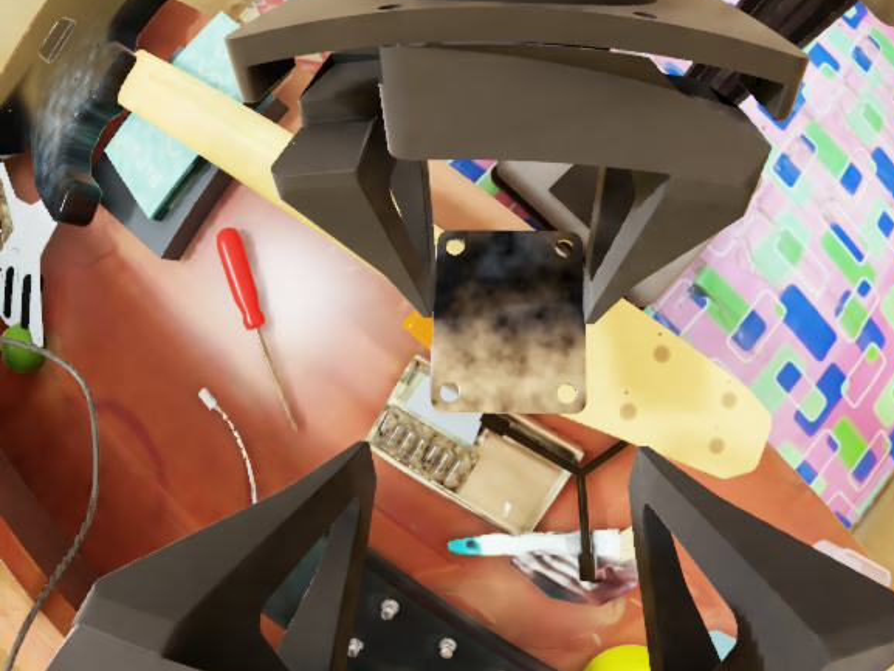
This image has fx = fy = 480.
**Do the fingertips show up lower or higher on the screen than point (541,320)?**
The fingertips are lower in the camera image.

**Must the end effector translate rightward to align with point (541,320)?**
Yes.

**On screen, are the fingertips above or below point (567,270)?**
The fingertips appear below point (567,270) in the picture.

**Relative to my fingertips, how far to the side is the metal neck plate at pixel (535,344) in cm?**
It's 1.0 cm to the right.

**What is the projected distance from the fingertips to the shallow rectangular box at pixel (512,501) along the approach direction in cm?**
I'd say 18.6 cm.

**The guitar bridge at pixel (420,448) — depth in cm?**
I'd say 37.0 cm.

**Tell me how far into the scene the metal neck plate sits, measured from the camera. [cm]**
15.5 cm, roughly.

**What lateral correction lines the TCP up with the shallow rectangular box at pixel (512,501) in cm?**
Roughly 0.7 cm to the right.

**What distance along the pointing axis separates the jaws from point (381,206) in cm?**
Point (381,206): 1.0 cm.

